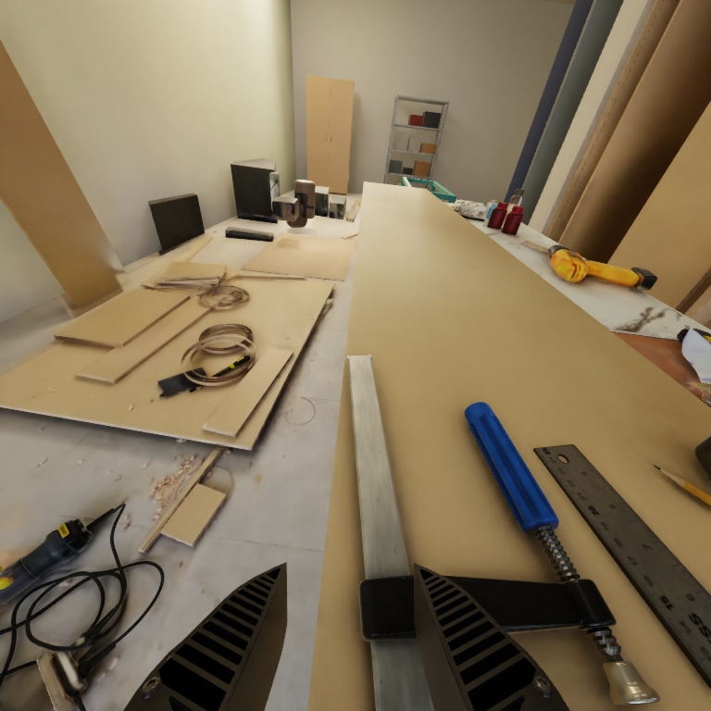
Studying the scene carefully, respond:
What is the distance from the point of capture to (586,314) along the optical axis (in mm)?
470

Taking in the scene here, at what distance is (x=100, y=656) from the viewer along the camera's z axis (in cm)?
62.2

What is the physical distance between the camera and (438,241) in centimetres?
77.0

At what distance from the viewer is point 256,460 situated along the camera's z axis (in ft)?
3.506

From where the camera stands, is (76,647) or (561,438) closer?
(561,438)

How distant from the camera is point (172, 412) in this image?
1.143 m

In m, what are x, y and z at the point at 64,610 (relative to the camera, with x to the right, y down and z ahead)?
(-0.735, 0.644, 0.703)

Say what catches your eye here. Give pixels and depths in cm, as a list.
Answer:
- light wood panel (293, 323): 176.1 cm
- small light board (224, 421): 110.7 cm
- small light wood rectangle (184, 524): 85.9 cm

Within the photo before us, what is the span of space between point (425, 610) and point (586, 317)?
0.537 metres

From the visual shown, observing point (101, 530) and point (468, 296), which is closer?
point (468, 296)

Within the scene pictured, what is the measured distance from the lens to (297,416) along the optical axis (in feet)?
4.114

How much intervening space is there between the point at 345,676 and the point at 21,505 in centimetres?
133.7

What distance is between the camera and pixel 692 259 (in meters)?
0.984

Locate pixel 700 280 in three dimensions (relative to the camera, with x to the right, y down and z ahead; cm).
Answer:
(118.3, -25.9, 95.4)

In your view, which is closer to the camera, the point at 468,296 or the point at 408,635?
the point at 408,635

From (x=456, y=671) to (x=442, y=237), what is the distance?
877 mm

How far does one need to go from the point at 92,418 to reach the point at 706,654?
1.539m

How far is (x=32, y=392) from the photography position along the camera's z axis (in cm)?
116.9
